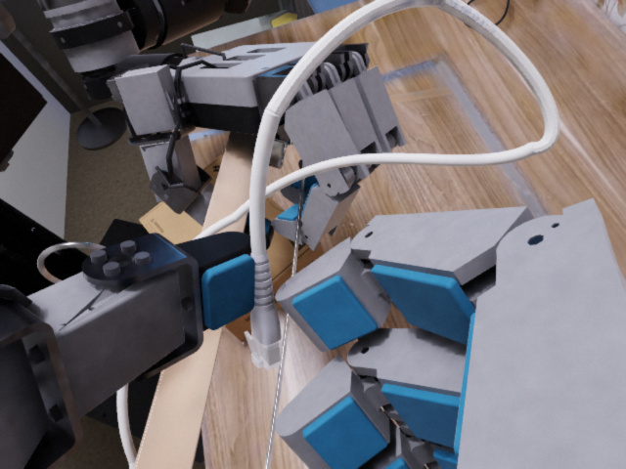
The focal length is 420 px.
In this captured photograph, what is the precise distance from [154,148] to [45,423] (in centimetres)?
21.8

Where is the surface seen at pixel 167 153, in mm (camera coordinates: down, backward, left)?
(-54, -280, 98)

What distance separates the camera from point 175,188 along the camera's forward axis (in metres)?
0.29

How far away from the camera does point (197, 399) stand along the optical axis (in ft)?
0.73

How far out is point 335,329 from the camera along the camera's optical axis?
131 millimetres

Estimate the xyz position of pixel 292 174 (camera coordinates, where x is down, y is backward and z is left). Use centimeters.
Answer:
(-3.0, -20.8, 1.0)

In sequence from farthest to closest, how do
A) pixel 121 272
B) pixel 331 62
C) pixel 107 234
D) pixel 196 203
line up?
pixel 107 234 > pixel 196 203 > pixel 331 62 > pixel 121 272

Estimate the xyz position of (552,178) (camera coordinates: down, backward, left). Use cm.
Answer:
(-7.4, -54.8, -31.5)

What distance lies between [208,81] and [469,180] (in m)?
0.41

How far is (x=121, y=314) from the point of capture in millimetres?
104

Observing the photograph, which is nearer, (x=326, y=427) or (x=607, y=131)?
(x=326, y=427)

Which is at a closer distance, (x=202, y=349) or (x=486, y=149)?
(x=202, y=349)

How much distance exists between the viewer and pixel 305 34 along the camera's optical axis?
0.77 meters

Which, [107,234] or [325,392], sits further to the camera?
[107,234]

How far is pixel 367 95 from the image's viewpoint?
287 millimetres

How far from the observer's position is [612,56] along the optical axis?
0.62 meters

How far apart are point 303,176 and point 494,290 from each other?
5.65 inches

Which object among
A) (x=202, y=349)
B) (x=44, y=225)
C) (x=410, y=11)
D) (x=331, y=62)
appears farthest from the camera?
(x=44, y=225)

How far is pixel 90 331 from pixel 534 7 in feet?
2.77

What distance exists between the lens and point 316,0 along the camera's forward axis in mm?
1549

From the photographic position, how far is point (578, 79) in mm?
616

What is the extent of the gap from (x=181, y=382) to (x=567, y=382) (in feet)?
0.69

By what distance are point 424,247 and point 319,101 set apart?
0.18 m
